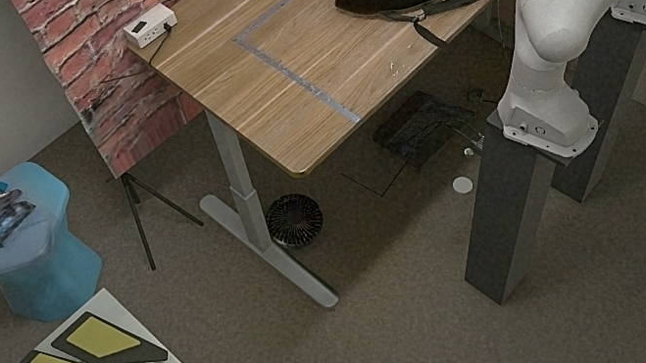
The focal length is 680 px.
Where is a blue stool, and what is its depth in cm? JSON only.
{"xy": [43, 263], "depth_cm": 215.2}
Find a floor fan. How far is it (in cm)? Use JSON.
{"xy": [295, 233], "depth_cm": 244.8}
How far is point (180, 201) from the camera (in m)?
2.672
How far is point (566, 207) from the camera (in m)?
2.424
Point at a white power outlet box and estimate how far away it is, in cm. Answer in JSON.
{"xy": [163, 19], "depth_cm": 198.2}
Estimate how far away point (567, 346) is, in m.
2.119
